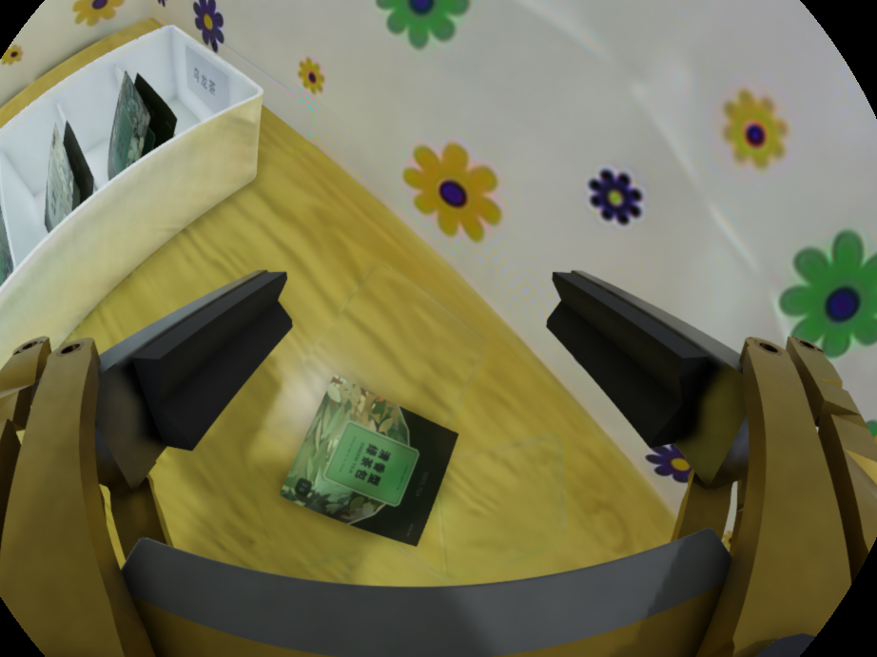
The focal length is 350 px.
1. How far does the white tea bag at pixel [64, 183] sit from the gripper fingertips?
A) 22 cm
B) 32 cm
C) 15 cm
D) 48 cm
A
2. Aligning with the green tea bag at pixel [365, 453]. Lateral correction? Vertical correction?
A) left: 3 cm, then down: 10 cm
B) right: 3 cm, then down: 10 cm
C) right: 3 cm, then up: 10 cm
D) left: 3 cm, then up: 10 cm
A
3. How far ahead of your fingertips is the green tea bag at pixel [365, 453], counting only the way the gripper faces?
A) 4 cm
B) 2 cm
B
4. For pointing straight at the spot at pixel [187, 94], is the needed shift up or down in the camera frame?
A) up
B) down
A
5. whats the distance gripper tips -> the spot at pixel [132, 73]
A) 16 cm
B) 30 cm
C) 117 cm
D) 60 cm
B
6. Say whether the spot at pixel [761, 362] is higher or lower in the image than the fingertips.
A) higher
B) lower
B
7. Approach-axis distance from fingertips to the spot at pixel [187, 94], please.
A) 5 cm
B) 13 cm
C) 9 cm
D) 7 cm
B
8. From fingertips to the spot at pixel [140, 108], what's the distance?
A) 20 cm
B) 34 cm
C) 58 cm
A
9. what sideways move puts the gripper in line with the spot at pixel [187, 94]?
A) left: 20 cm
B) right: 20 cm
A
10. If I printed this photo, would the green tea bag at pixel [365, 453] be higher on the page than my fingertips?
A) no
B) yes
A
